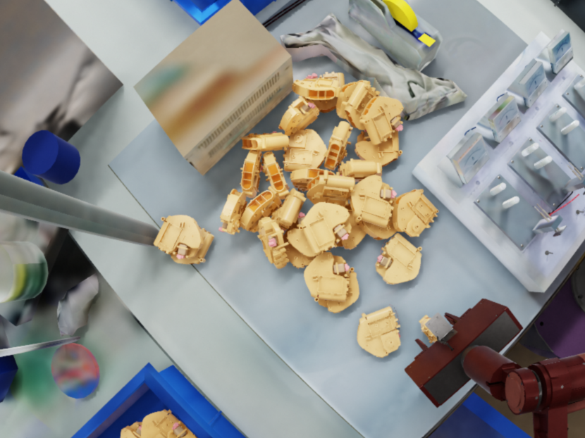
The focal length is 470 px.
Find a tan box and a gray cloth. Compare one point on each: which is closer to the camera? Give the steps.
Tan box: at (231, 80), depth ≈ 73.6 cm
Gray cloth: at (378, 70), depth ≈ 82.5 cm
Comparison: 73.6 < 82.5
Answer: tan box
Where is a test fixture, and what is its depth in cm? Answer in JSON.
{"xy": [486, 170], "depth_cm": 77.4}
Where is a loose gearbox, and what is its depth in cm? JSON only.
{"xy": [292, 207], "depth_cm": 75.9}
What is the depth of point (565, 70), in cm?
81.2
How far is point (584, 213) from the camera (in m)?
0.753
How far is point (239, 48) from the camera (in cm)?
74.9
